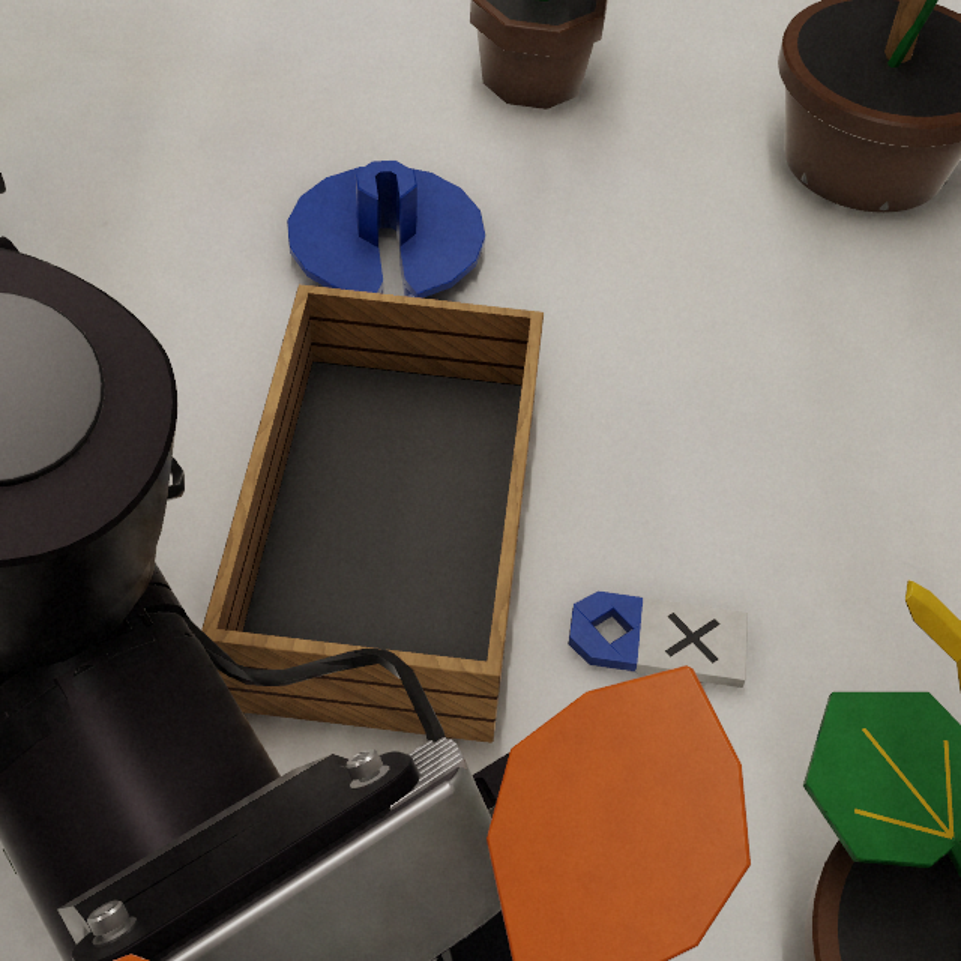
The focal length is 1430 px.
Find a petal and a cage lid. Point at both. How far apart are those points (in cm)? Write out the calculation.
Petal: pixel (575, 844), depth ≈ 18.5 cm
Cage lid: pixel (451, 230), depth ≈ 52.5 cm
Gap in the image plane ≈ 14.0 cm
Depth gap = 52.5 - 18.5 = 34.0 cm
Straight-line distance = √(gap in the image plane² + depth gap²) = √(14.0² + 34.0²) = 36.8 cm
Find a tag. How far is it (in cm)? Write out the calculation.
Pixel: (695, 644)
Edge pixels: (570, 624), (746, 650)
Apparent span = √((746 - 570)² + (650 - 624)²) = 178 px
Real span ≈ 5.2 cm
Distance from the camera = focal length · real span / apparent span = 1430 · 5.2 / 178 = 41.8 cm
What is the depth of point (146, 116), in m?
0.574
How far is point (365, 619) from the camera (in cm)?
42.1
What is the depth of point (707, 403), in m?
0.489
